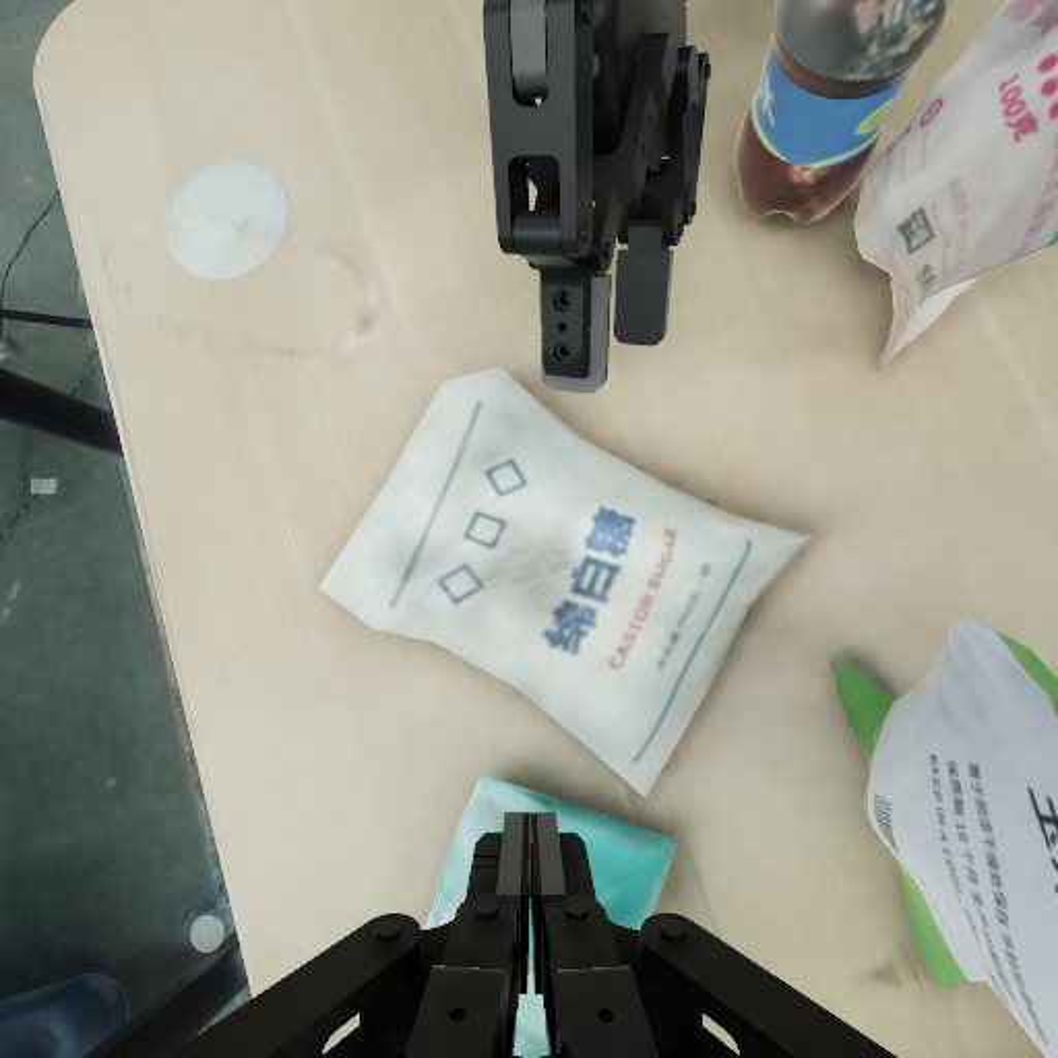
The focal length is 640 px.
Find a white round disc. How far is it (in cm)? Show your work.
Pixel: (213, 238)
Endpoints: (180, 264), (273, 171)
Apparent span = √((273 − 180)² + (264 − 171)²) = 132 px
Real span ≈ 7.7 cm
Depth = focal length × real span / apparent span = 640 × 7.7 / 132 = 37.3 cm
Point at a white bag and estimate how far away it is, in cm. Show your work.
Pixel: (641, 589)
Endpoints: (397, 461), (720, 662)
Apparent span = √((720 − 397)² + (662 − 461)²) = 380 px
Real span ≈ 17.9 cm
Depth = focal length × real span / apparent span = 640 × 17.9 / 380 = 30.1 cm
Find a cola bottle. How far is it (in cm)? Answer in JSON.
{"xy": [837, 81], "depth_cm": 23.7}
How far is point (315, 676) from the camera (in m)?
0.328
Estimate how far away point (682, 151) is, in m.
0.224
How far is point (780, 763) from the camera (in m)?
0.294
